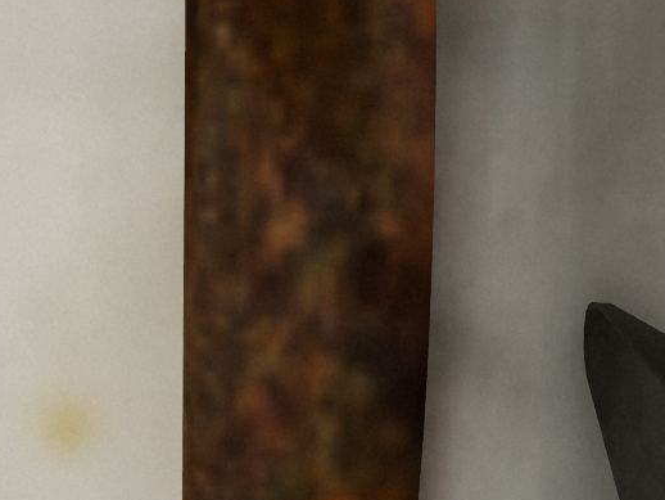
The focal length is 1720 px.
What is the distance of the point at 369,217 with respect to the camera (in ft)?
0.45

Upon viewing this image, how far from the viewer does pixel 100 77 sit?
759mm

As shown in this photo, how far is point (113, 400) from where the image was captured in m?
0.76

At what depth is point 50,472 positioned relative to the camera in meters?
0.76

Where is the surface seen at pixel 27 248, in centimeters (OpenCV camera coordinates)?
(-13.5, 0.0, 75.6)

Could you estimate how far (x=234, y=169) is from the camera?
5.34 inches

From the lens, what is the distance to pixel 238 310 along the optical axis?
0.14 meters

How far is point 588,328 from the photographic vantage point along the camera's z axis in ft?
0.54

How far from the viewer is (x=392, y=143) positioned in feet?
0.45

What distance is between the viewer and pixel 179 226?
0.76 m
